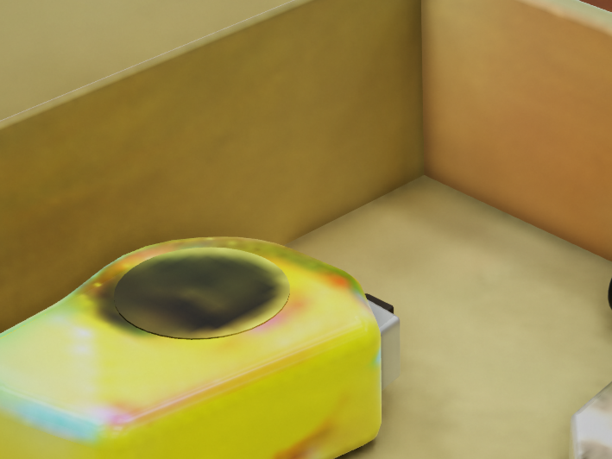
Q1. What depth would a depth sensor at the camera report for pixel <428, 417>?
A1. 390 mm

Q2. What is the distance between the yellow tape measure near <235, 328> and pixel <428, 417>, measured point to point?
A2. 44 mm

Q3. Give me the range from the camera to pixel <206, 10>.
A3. 416 mm

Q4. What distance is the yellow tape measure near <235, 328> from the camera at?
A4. 367 mm

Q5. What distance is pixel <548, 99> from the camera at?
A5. 431 mm

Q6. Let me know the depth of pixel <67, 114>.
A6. 391 mm

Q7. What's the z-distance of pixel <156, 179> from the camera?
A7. 412 mm

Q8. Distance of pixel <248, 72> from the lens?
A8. 420 mm

